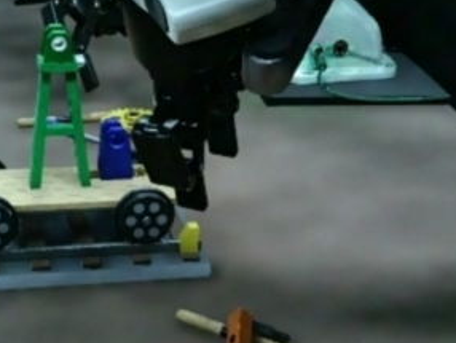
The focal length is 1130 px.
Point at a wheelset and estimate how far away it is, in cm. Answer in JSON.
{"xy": [150, 224], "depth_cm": 98.4}
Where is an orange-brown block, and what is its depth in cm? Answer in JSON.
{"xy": [236, 326], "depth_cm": 87.4}
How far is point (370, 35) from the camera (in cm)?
150.6
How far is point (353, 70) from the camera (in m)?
1.509
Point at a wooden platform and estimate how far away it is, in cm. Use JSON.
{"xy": [56, 184], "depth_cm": 100.8}
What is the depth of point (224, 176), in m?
1.212
